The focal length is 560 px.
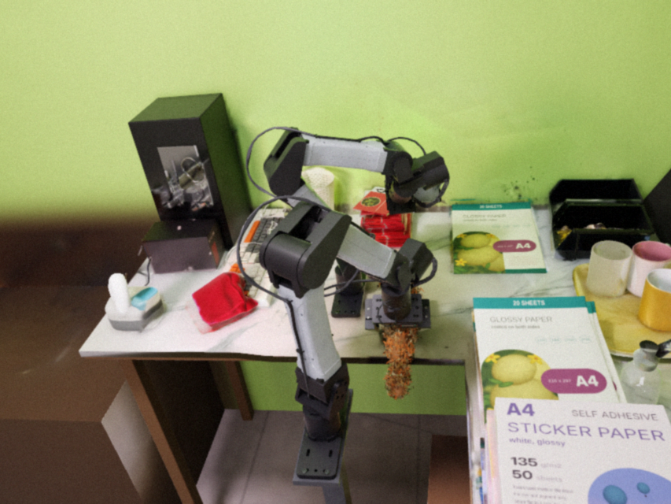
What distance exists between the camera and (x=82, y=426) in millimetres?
1488

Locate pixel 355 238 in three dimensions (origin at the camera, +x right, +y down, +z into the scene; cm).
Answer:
(3.3, -2.2, 89.4)

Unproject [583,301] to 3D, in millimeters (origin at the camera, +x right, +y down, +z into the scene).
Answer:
(495, 98, 1119)

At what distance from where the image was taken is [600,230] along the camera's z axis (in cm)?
131.3

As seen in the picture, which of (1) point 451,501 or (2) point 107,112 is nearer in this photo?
(1) point 451,501

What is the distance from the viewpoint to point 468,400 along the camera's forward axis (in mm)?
1059

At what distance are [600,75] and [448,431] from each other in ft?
4.331

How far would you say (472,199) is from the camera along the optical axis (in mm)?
1623

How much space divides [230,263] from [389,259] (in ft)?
2.125

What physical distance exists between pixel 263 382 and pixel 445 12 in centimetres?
146.6

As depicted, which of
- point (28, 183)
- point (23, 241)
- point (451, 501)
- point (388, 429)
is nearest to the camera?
point (451, 501)

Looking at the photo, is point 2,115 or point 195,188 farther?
point 2,115

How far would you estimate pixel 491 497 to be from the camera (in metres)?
0.780

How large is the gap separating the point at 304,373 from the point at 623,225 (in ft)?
3.118

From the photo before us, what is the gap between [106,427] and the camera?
4.881 ft

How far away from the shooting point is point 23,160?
5.779 feet

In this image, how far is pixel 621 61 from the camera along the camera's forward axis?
1362mm
